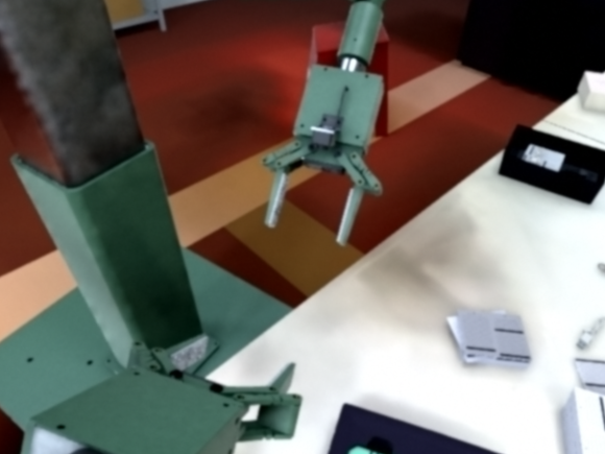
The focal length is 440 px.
> Does the black rectangular container located at (584,187) sit beyond the 0.4 metres mark from the camera? Return a boolean.
True
> How much distance separates the camera from the spot at pixel (500,235), in m?
Estimated at 0.698 metres.
> camera to the spot at pixel (23,362) distance pls
Answer in m.
Maybe 1.004 metres.
